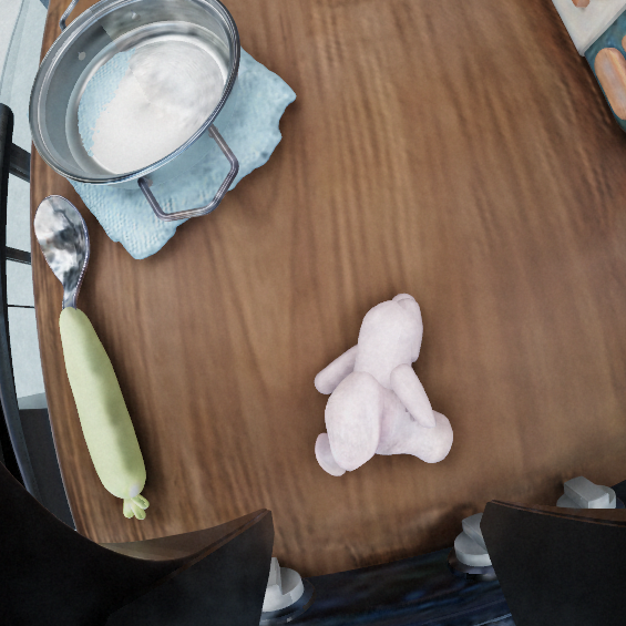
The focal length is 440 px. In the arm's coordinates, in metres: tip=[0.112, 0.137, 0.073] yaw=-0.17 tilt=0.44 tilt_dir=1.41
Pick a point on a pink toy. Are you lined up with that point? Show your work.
Pink toy: at (388, 423)
Where the gripper would land: (364, 452)
Error right in the picture ≈ 0.007 m
Error up in the picture ≈ 0.019 m
Picture right, in the arm's axes = (cos(yaw), sin(yaw)) = (cos(-0.17), sin(-0.17)) = (0.986, -0.169)
Picture up, in the arm's axes = (-sin(yaw), cos(yaw)) = (0.169, 0.986)
Move = error right × picture right + error up × picture up = 0.007 × (0.986, -0.169) + 0.019 × (0.169, 0.986) = (0.010, 0.018) m
New position = tip + move = (0.112, 0.137) + (0.010, 0.018) = (0.122, 0.155) m
Distance to move = √(0.010² + 0.018²) = 0.021 m
Lined up (within 0.02 m)? 0.021 ≥ 0.02, so no
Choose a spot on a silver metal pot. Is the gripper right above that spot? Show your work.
Silver metal pot: at (165, 93)
Where the gripper would land: (364, 452)
Error right in the picture ≈ -0.093 m
Error up in the picture ≈ 0.162 m
Picture right, in the arm's axes = (cos(yaw), sin(yaw)) = (cos(-0.17), sin(-0.17)) = (0.986, -0.169)
Picture up, in the arm's axes = (-sin(yaw), cos(yaw)) = (0.169, 0.986)
Move = error right × picture right + error up × picture up = -0.093 × (0.986, -0.169) + 0.162 × (0.169, 0.986) = (-0.064, 0.175) m
New position = tip + move = (0.112, 0.137) + (-0.064, 0.175) = (0.048, 0.312) m
Distance to move = √((-0.064)² + 0.175²) = 0.186 m
Lined up (within 0.02 m)? 0.186 ≥ 0.02, so no
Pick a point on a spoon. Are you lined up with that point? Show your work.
Spoon: at (95, 411)
Where the gripper would land: (364, 452)
Error right in the picture ≈ -0.113 m
Error up in the picture ≈ 0.016 m
Picture right, in the arm's axes = (cos(yaw), sin(yaw)) = (cos(-0.17), sin(-0.17)) = (0.986, -0.169)
Picture up, in the arm's axes = (-sin(yaw), cos(yaw)) = (0.169, 0.986)
Move = error right × picture right + error up × picture up = -0.113 × (0.986, -0.169) + 0.016 × (0.169, 0.986) = (-0.109, 0.035) m
New position = tip + move = (0.112, 0.137) + (-0.109, 0.035) = (0.003, 0.172) m
Distance to move = √((-0.109)² + 0.035²) = 0.114 m
Lined up (within 0.02 m)? 0.114 ≥ 0.02, so no
